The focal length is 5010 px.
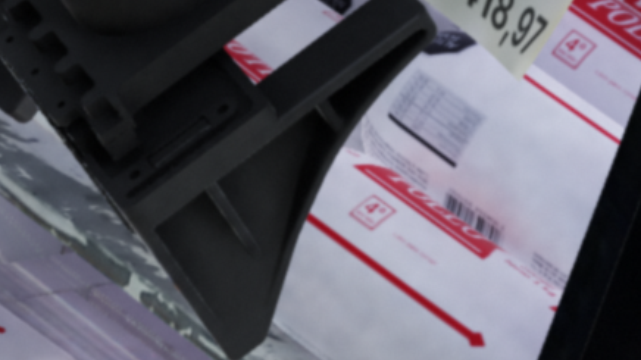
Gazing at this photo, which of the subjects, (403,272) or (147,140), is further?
(403,272)

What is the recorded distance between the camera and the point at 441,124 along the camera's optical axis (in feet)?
6.332

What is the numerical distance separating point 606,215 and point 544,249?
198mm

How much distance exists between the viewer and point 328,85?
1372 mm

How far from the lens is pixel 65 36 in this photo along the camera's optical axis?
1.401 meters

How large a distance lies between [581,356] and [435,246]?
9.79 inches

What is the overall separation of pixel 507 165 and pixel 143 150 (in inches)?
21.36

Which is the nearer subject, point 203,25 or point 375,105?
point 203,25

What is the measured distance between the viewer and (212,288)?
4.639 feet

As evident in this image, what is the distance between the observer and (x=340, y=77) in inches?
54.02

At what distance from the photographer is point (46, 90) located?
1.398 metres

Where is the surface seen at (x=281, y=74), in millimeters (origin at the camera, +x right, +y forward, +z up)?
(-11, 1384, 29)

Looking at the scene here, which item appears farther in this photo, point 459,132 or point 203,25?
point 459,132

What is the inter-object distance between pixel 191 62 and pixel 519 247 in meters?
0.541

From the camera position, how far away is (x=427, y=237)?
1896 mm

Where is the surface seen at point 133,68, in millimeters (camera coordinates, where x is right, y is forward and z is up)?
(-51, 1377, 31)

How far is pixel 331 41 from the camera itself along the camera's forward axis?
138.3 centimetres

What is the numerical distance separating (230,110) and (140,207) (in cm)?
3.7

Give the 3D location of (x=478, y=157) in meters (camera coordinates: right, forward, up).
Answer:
(0.060, 1.918, 0.008)

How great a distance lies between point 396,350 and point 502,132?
97 millimetres

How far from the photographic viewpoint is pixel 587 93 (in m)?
1.980
